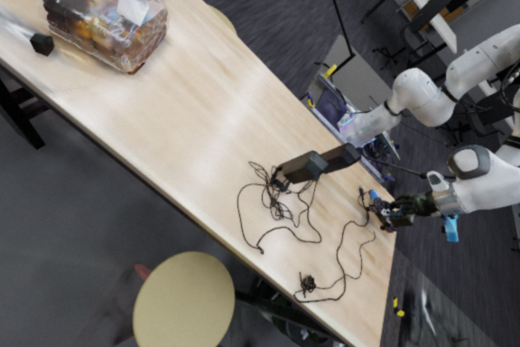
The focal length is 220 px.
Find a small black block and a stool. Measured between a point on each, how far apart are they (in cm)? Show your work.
Small black block: at (38, 41), depth ≈ 44.8 cm
Stool: at (178, 289), depth ≈ 73.5 cm
Gap across the image ≈ 68.8 cm
Depth gap = 73.5 − 44.8 = 28.7 cm
Distance = √(gap across the image² + depth gap²) = √(68.8² + 28.7²) = 74.5 cm
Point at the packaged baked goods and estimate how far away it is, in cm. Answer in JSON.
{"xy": [110, 35], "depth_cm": 47.1}
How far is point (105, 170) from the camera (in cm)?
131.7
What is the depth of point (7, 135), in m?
1.153
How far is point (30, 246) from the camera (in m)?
1.065
